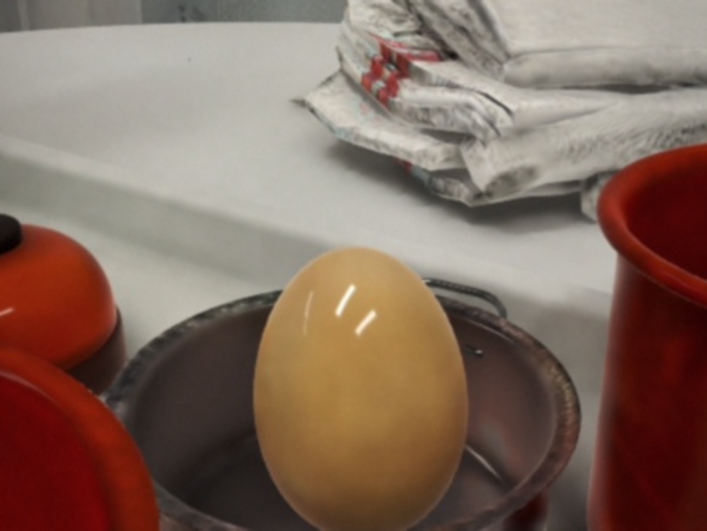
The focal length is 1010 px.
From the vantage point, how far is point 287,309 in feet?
0.658

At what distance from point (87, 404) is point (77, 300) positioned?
10.0 cm

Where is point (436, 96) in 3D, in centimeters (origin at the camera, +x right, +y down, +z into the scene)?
(3.3, -6.6, 39.7)

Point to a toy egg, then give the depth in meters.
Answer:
(386, 353), 0.193 meters

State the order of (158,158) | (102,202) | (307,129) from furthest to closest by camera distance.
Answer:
1. (307,129)
2. (158,158)
3. (102,202)

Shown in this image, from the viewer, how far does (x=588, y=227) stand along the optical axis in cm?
39.9

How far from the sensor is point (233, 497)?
24.1cm

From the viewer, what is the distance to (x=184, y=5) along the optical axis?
48.97 inches

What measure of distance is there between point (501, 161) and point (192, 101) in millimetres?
243

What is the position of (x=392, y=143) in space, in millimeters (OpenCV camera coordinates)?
(16, -49, 412)

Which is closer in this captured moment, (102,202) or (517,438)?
(517,438)

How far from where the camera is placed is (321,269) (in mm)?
201

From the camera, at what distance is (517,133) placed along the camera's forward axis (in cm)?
37.1

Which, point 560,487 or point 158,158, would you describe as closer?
point 560,487

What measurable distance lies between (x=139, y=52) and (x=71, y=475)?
0.522m

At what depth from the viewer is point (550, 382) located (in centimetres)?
21.7

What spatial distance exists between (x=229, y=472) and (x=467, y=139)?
180mm

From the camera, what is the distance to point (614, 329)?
0.198m
